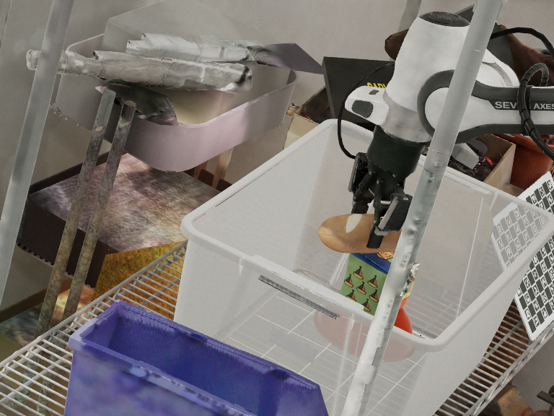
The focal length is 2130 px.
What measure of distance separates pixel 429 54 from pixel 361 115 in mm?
139

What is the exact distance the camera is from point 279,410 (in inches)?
109.52

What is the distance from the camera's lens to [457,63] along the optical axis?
2.302 meters

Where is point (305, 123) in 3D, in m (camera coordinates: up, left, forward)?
(0.131, -0.045, 3.323)

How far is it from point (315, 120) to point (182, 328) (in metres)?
0.738

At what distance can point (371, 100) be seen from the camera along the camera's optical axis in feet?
9.715

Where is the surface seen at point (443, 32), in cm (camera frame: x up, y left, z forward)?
(23.9, -22.7, 289.0)

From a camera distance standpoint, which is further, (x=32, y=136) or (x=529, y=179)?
(x=529, y=179)

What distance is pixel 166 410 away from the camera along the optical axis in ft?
8.859

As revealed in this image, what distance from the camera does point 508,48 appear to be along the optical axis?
3504 millimetres

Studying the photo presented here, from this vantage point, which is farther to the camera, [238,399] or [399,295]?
[238,399]

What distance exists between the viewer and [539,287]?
133.46 inches

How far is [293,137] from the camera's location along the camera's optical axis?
330.6cm

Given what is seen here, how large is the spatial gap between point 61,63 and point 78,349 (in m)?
0.974

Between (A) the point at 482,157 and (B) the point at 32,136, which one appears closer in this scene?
(B) the point at 32,136

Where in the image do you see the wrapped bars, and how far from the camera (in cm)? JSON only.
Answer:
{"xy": [187, 63], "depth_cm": 366.9}

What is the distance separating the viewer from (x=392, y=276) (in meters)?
2.411

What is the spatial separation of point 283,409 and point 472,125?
17.69 inches
